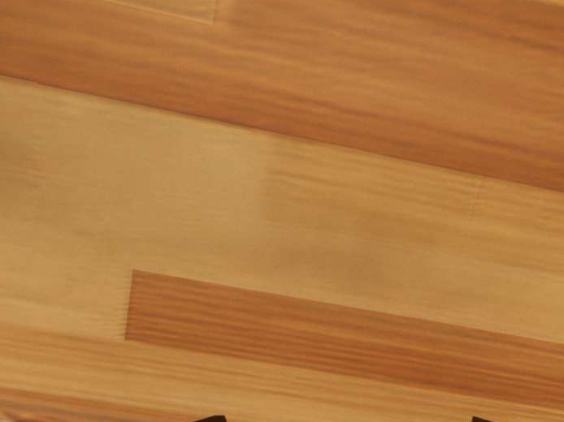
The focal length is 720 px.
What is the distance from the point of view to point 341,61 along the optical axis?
0.233 m

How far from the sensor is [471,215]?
0.252 meters

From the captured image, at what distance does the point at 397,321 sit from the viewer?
270mm

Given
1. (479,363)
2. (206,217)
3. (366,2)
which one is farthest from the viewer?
(479,363)

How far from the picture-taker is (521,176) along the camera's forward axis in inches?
9.71

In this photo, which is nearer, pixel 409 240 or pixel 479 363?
pixel 409 240

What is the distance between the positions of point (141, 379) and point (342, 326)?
0.081 metres

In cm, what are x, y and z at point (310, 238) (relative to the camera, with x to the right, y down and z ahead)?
(1.0, 1.0, 25.7)

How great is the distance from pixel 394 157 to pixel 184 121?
71 millimetres

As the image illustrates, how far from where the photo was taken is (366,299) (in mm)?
266

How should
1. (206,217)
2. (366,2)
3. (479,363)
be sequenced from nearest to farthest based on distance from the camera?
(366,2)
(206,217)
(479,363)

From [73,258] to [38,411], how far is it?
0.231 feet

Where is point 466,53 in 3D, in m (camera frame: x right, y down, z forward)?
(0.059, -0.050, 0.231)

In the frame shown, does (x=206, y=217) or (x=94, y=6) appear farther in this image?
(x=206, y=217)

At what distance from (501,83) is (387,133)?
1.59 inches

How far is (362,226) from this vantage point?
0.255 metres

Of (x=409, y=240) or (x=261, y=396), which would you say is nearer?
(x=409, y=240)

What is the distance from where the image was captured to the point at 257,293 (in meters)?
0.266

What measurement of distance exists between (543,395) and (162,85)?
0.619 ft

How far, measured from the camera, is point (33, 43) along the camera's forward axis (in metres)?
0.232

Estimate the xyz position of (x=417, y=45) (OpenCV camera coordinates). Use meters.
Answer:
(0.043, -0.052, 0.230)

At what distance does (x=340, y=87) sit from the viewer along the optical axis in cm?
23.6

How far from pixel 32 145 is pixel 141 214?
0.135 ft
